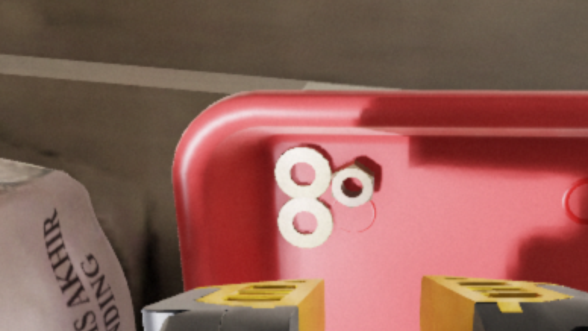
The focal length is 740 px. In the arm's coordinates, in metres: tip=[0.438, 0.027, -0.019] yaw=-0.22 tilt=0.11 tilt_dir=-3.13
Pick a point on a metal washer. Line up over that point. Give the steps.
Metal washer: pixel (288, 160)
Spot straight below the gripper: (388, 208)
Error right in the image ≈ -0.033 m
Error up in the image ≈ 0.017 m
Image right, in the arm's axes = (cos(yaw), sin(yaw)) = (cos(-0.22), sin(-0.22)) = (0.976, -0.218)
Image up, in the arm's axes = (-sin(yaw), cos(yaw)) = (0.218, 0.976)
Move = error right × image right + error up × image up = -0.033 × (0.976, -0.218) + 0.017 × (0.218, 0.976) = (-0.029, 0.024) m
New position = tip + move = (0.438, 0.027) + (-0.029, 0.024) = (0.409, 0.051) m
Distance to move = √((-0.029)² + 0.024²) = 0.038 m
Lined up to begin with (within 0.02 m)? 0.038 ≥ 0.02, so no
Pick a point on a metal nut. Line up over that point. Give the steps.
Metal nut: pixel (369, 176)
Spot straight below the gripper: (388, 208)
Error right in the image ≈ -0.006 m
Error up in the image ≈ 0.014 m
Image right, in the arm's axes = (cos(yaw), sin(yaw)) = (cos(-0.22), sin(-0.22)) = (0.976, -0.218)
Image up, in the arm's axes = (-sin(yaw), cos(yaw)) = (0.218, 0.976)
Move = error right × image right + error up × image up = -0.006 × (0.976, -0.218) + 0.014 × (0.218, 0.976) = (-0.003, 0.015) m
New position = tip + move = (0.438, 0.027) + (-0.003, 0.015) = (0.435, 0.042) m
Distance to move = √((-0.003)² + 0.015²) = 0.015 m
Lined up to begin with (within 0.02 m)? 0.015 < 0.02, so yes
